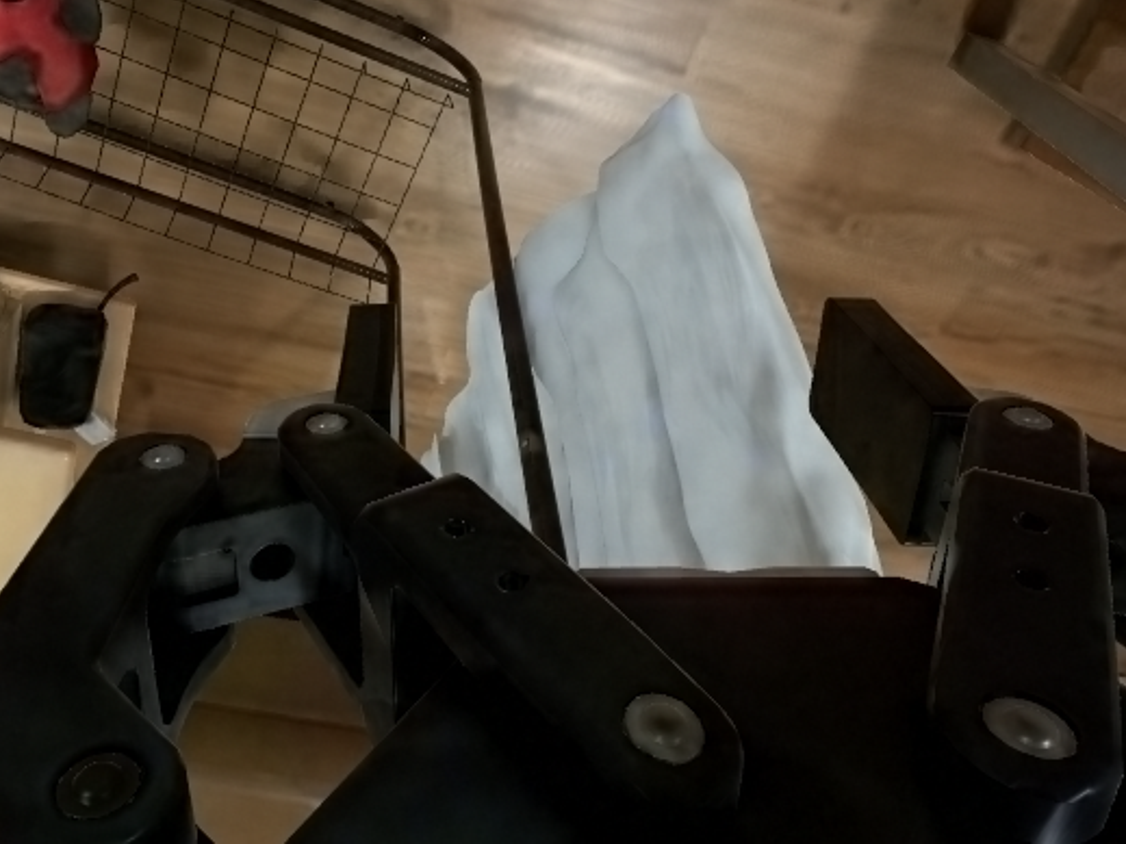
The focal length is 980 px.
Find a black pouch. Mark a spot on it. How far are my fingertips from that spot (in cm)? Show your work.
Where the fingertips would meet: pixel (598, 337), depth ≈ 16.8 cm
Black pouch: pixel (79, 352), depth ≈ 137.0 cm
Ahead = object depth − fingertip depth = 137.0 − 16.8 = 120.2 cm
Right of the fingertips ≈ -51.0 cm
Down from the fingertips ≈ 3.9 cm
Distance = √(ahead² + right² + down²) = √(120.2² + (-51.0)² + 3.9²) = 130.6 cm
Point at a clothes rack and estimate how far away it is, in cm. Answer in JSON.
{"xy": [513, 343], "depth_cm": 76.5}
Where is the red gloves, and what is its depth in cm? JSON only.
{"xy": [33, 22], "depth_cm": 112.2}
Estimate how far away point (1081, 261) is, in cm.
155.8
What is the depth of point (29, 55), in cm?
114.3
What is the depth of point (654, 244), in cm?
60.7
